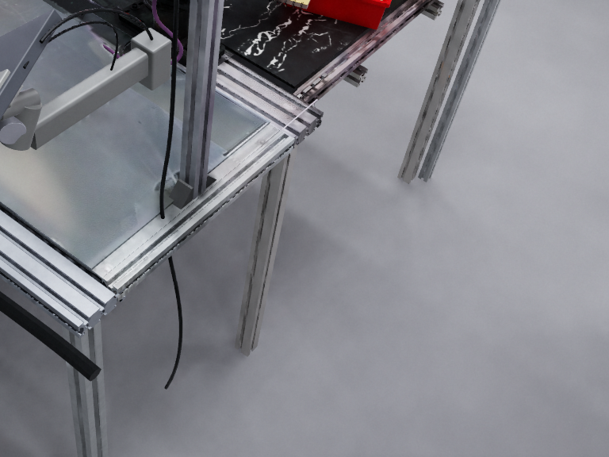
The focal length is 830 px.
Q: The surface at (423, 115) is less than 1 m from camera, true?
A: no
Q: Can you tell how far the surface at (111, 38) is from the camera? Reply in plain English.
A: Measured from the camera, the surface at (111, 38) is 1.44 m away.
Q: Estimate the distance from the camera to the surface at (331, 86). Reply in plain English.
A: Relative to the camera, the surface at (331, 86) sits at a depth of 1.50 m.
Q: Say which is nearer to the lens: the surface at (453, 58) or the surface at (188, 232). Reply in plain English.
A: From the camera's viewpoint, the closer of the surface at (453, 58) and the surface at (188, 232) is the surface at (188, 232).
